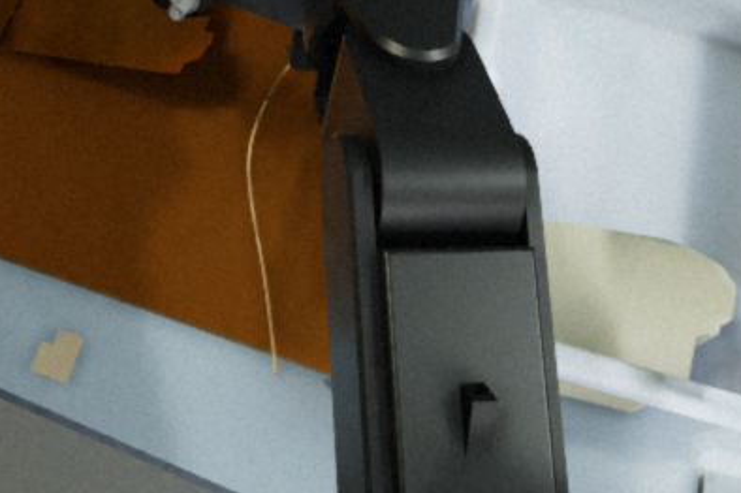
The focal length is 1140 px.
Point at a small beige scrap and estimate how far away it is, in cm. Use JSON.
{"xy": [59, 356], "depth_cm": 60.0}
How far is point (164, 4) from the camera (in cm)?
54.7
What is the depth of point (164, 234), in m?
0.630
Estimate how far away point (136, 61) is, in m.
0.631
